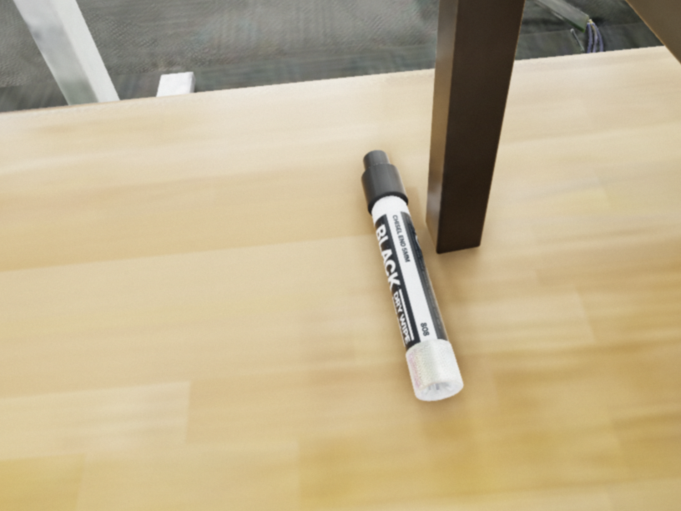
What distance is the black marker at (421, 323) from the camera at? In cm, please. Roughly is fine. Digits only. 24
Distance of the spot at (527, 258) from camera < 42 cm? Yes or no? Yes
How much distance separates the camera from the spot at (446, 489)? In cm, please. Roughly is fine. Digits only. 22
Which object has the greater depth, the spot at (441, 54) or the spot at (40, 406)? spot at (40, 406)
What distance separates the spot at (315, 369) from the camera? In cm, please. Roughly is fine. Digits only. 25
